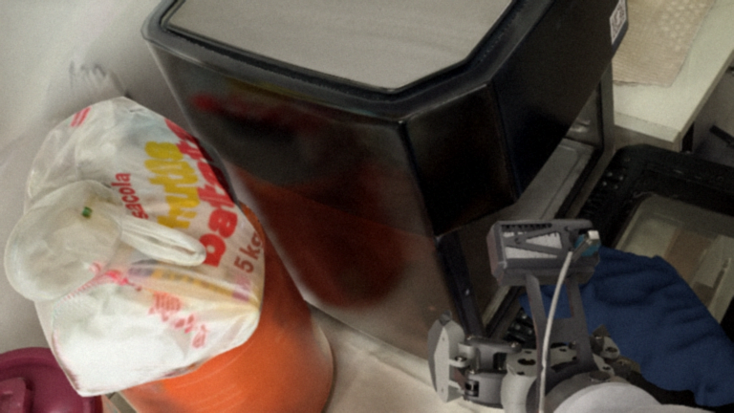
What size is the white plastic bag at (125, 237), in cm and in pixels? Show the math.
Physical size ≈ 24.1 cm
Edges: (60, 123), (199, 367)
Size in the image = sqrt((199 - 60)^2 + (367 - 123)^2) = 281 px
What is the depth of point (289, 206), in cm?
76.4
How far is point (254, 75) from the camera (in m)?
0.64
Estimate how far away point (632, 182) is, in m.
0.91
